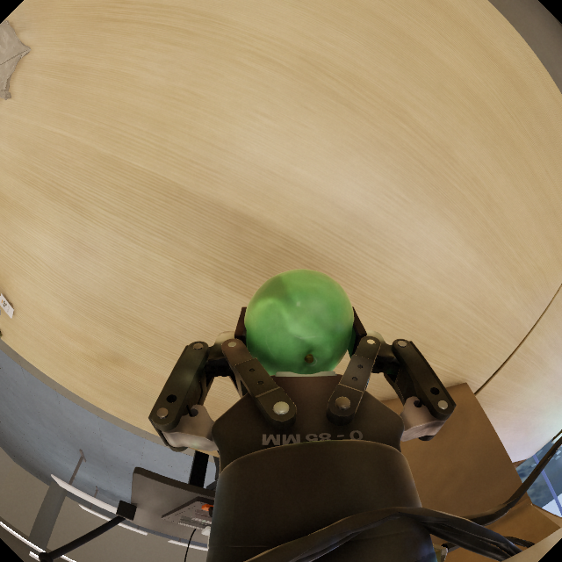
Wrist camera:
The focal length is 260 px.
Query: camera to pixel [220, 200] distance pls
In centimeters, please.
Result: roughly 24.3 cm
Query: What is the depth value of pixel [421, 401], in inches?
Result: roughly 4.2 in
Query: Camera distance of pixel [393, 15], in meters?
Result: roughly 0.150 m
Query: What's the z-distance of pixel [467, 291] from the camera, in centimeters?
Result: roughly 29.1 cm
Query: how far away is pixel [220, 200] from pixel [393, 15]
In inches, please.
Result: roughly 10.8 in
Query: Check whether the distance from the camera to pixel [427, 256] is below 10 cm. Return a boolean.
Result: false
